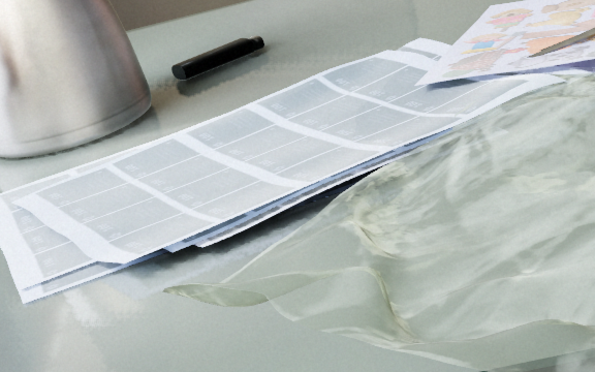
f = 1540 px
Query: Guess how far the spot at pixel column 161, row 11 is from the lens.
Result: About 184.2 centimetres from the camera.
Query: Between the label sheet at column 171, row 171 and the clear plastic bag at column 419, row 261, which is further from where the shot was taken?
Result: It's the label sheet.
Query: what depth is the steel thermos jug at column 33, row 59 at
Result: 110.9 centimetres, roughly.
